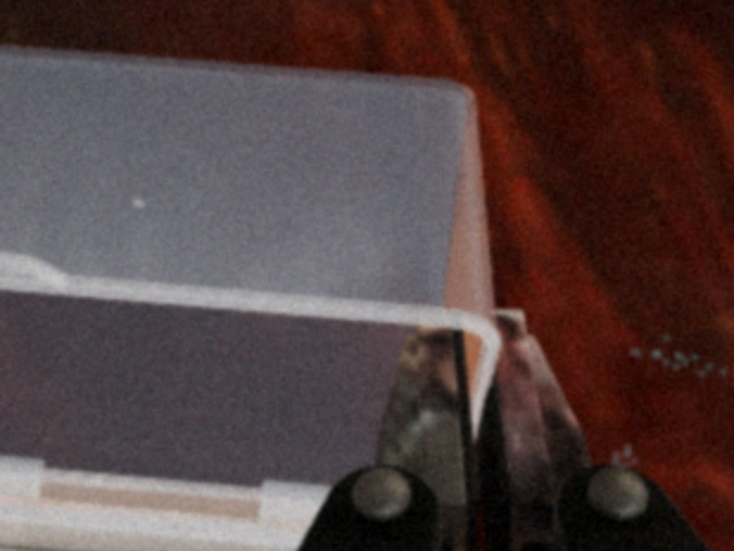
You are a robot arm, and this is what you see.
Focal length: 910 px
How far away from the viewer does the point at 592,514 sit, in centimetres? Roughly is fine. 9
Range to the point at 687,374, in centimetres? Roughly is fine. 22
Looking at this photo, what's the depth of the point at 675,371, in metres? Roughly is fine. 0.22
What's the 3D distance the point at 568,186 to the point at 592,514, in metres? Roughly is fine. 0.14
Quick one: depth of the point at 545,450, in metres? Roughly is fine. 0.11
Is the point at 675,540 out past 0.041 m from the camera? yep
